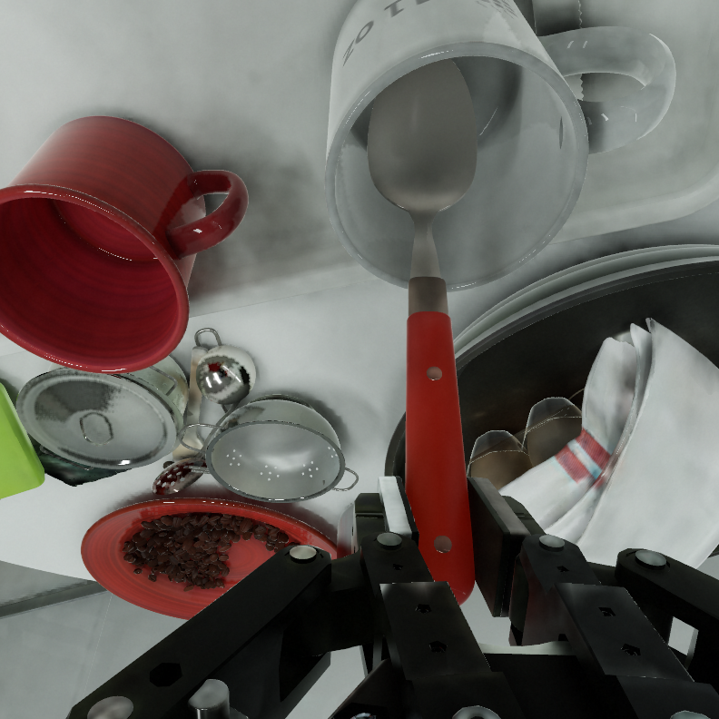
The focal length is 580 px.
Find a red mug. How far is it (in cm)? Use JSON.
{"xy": [102, 211], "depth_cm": 20.9}
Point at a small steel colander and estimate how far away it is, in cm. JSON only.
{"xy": [295, 437], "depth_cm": 43.1}
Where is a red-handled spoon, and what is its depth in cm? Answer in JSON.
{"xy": [416, 105], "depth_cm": 21.2}
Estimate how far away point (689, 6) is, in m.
0.227
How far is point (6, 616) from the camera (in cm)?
112.3
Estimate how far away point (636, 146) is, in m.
0.268
